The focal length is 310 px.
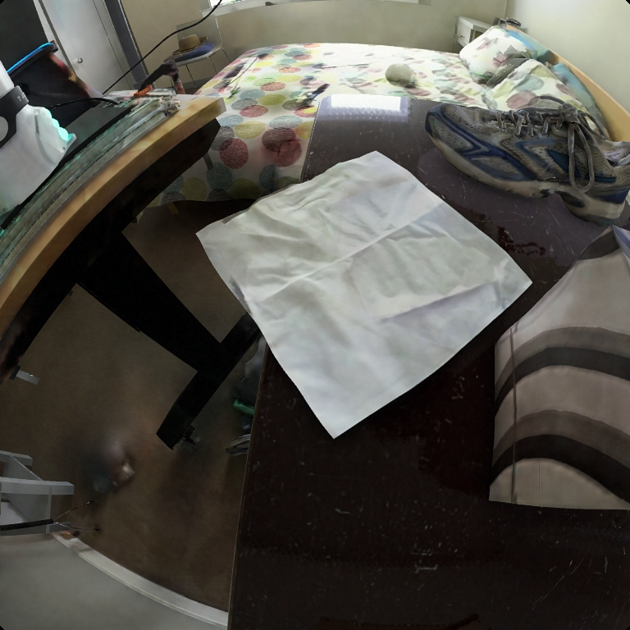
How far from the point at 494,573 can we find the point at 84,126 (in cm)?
72.7

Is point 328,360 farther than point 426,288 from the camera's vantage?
No

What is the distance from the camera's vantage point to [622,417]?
64mm

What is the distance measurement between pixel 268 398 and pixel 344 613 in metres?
0.16

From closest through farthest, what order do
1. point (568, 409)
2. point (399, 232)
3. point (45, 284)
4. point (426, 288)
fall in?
point (568, 409)
point (426, 288)
point (399, 232)
point (45, 284)

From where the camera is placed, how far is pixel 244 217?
0.26 meters

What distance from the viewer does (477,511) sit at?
0.15m

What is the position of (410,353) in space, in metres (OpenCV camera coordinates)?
(0.064, 0.026, 0.195)

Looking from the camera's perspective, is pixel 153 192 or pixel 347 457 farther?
pixel 153 192

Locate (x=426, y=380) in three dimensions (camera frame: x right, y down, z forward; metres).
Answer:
(0.074, 0.043, 0.191)

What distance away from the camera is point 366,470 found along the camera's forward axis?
16.9cm

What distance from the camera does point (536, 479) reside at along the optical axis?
4.18 inches

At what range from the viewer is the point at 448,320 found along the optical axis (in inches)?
7.99

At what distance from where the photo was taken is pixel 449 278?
8.72 inches

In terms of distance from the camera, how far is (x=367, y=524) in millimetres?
153

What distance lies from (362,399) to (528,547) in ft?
0.54

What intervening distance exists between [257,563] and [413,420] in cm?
13.8
